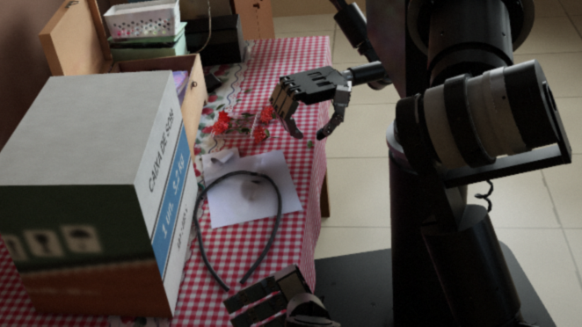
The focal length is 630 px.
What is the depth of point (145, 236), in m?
1.11
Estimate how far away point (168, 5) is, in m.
1.92
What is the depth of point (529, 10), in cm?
84.0
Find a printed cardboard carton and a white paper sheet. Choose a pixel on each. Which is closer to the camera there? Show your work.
Printed cardboard carton: at (123, 141), depth ≈ 116.5 cm
White paper sheet: at (232, 209), depth ≈ 146.5 cm
Comparison: 116.5 < 146.5
Answer: printed cardboard carton
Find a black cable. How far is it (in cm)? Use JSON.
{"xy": [278, 222], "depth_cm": 139.5}
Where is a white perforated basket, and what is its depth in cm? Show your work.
Location: (165, 13)
Edges: (107, 25), (180, 15)
Size in pixels = √((180 - 107)² + (25 - 15)²) = 74 px
Actual size ≈ 21.9 cm
Depth = focal length · actual size / size in pixels = 630 · 21.9 / 74 = 186.4 cm
